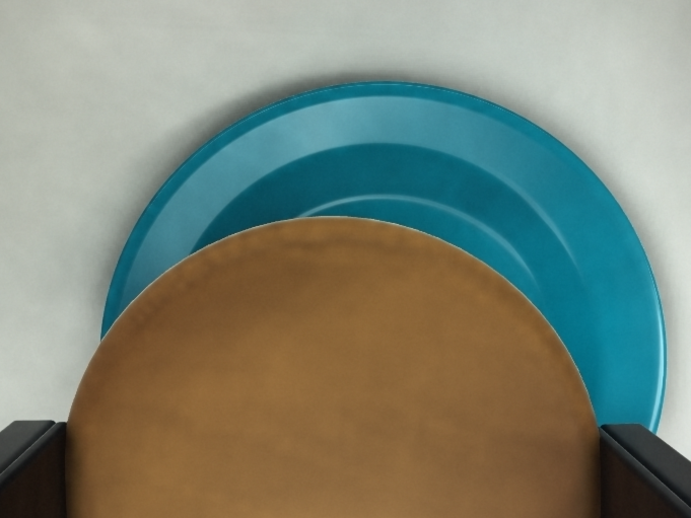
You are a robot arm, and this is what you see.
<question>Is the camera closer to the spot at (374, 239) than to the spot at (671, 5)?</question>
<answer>Yes</answer>
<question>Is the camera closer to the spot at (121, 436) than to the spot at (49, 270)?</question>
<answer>Yes</answer>
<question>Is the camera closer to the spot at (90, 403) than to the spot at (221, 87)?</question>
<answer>Yes</answer>
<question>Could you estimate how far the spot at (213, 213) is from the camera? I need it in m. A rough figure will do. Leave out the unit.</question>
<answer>0.16</answer>
